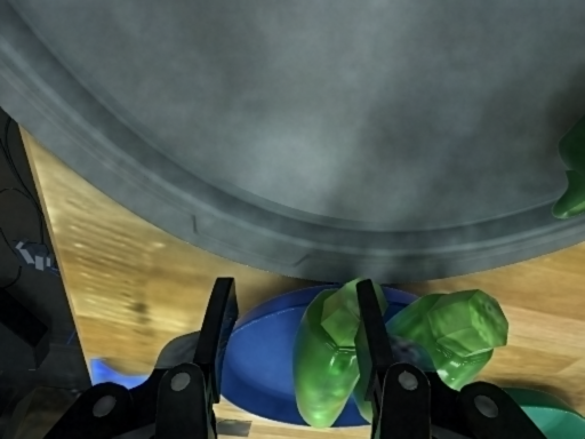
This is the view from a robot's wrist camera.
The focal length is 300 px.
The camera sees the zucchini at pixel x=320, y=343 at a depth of 13.0 centimetres.
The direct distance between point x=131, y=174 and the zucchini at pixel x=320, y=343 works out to 10.6 centimetres.
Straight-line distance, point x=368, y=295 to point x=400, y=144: 6.2 centimetres.
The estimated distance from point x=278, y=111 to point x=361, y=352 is 9.3 centimetres.
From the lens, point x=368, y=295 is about 11.3 centimetres away.
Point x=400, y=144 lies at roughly 12.4 centimetres from the camera.
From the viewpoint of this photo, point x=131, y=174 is 12.6 centimetres away.
